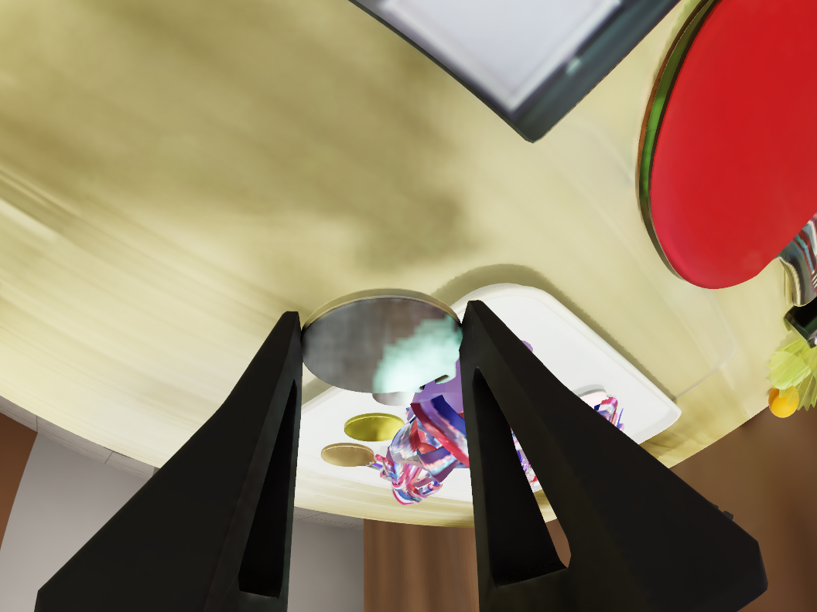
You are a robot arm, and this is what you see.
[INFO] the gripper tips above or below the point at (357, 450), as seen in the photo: above
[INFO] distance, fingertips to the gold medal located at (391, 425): 18 cm
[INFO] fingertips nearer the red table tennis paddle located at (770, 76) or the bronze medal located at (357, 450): the red table tennis paddle
